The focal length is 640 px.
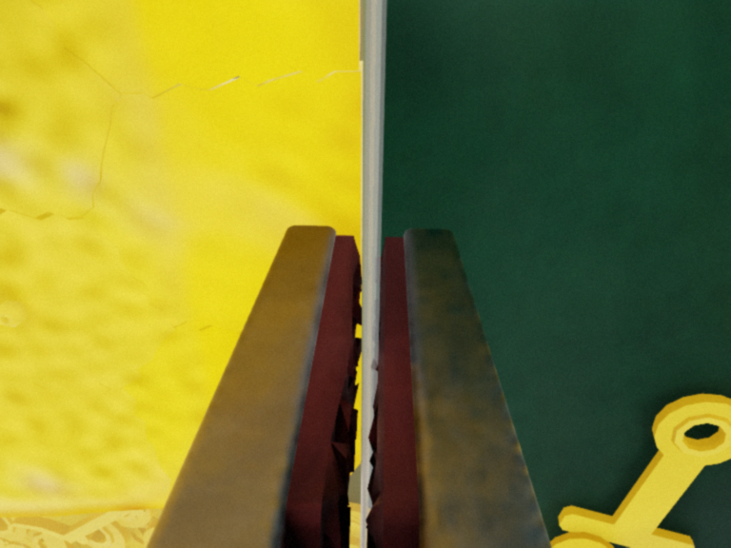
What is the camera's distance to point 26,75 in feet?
0.240

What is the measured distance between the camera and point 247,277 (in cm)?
8.6

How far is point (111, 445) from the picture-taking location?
10.5 cm

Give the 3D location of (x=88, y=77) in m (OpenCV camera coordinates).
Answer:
(-0.032, -0.022, 0.073)

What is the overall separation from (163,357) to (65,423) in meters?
0.022

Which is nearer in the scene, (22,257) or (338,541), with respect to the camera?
(338,541)

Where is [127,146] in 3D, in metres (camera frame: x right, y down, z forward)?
(-0.029, -0.015, 0.078)

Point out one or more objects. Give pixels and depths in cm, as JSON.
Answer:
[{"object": "yellow plastic toy", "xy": [643, 518], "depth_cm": 16.1}]

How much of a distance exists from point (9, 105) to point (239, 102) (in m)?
0.028

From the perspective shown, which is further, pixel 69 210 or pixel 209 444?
pixel 69 210

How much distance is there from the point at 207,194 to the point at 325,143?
0.017 metres

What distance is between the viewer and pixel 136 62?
0.072 meters

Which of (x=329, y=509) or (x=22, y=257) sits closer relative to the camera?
(x=329, y=509)

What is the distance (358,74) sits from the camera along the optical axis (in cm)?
6.8

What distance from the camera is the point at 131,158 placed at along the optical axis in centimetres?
7.9

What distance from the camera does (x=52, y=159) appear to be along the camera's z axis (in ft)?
0.260

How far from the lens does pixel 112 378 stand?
0.098m

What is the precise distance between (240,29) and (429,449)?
1.96 inches
